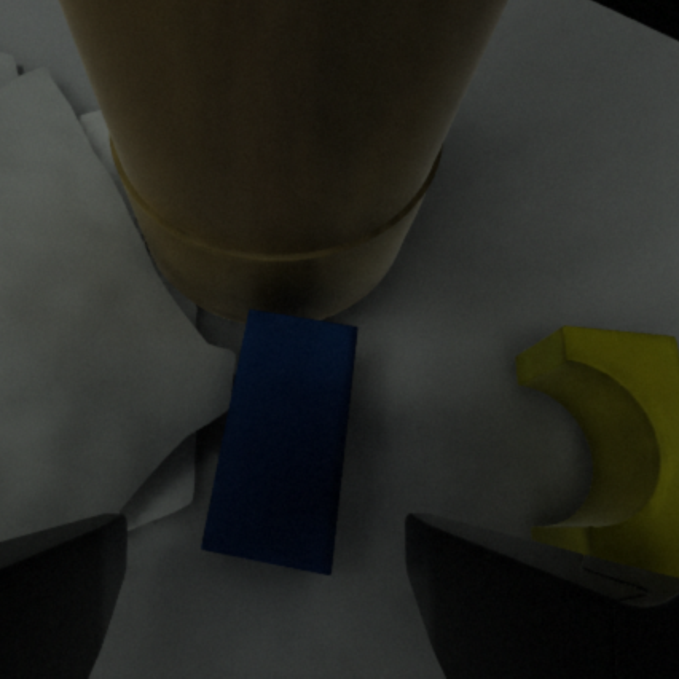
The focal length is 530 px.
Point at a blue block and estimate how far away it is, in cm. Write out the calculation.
Location: (281, 485)
Opposite edges: (265, 562), (313, 320)
Span in the image = √((313 − 265)² + (562 − 320)²) = 247 px
Real span ≈ 5.9 cm
Distance = focal length × real span ÷ span in the image = 530 × 5.9 ÷ 247 = 12.7 cm
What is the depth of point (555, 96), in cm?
21.4
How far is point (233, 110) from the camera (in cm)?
8.6
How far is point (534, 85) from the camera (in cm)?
21.6
